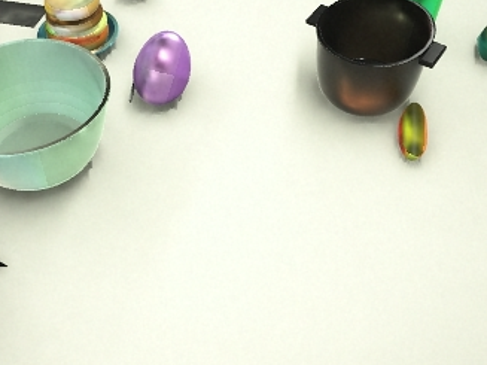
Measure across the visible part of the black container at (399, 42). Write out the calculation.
True span ≈ 11.6 cm
Edges: (315, 66), (433, 41)
Span in pixels = sqrt((433 - 315)^2 + (66 - 41)^2) = 121 px
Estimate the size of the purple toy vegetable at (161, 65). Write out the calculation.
True span ≈ 8.0 cm
Edges: (157, 105), (166, 30)
Span in pixels = sqrt((166 - 157)^2 + (105 - 30)^2) = 76 px
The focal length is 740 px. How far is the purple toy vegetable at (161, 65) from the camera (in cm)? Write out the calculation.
Depth = focal length * true span / span in pixels = 740 * 8.0 / 76 = 77.9 cm
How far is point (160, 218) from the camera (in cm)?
67.6
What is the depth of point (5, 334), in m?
0.60
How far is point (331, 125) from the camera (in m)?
0.75
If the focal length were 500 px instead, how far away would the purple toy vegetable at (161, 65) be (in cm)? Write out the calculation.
Depth = focal length * true span / span in pixels = 500 * 8.0 / 76 = 52.6 cm
